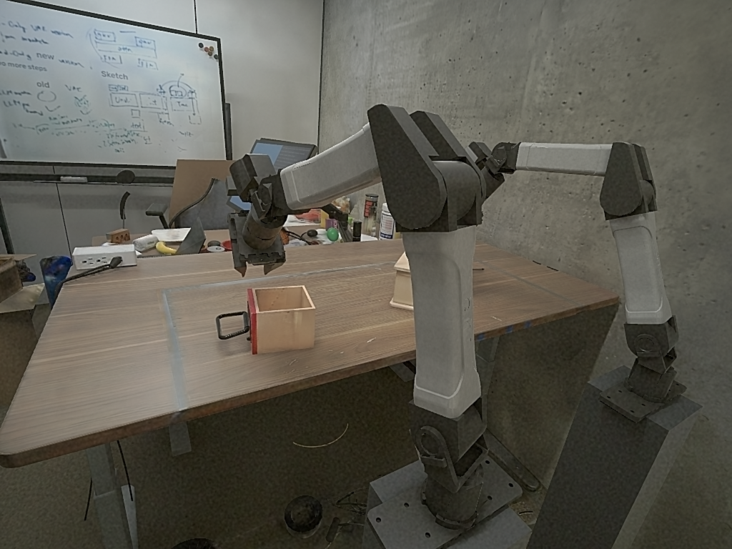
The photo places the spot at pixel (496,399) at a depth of 1.696 m.
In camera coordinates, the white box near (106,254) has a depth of 1.017 m.
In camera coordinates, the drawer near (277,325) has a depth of 0.706 m.
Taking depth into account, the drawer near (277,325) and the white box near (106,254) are 0.641 m apart.
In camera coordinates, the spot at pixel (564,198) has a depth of 1.322 m.
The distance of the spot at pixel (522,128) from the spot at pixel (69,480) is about 2.148 m.
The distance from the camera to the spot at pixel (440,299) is 0.372 m.
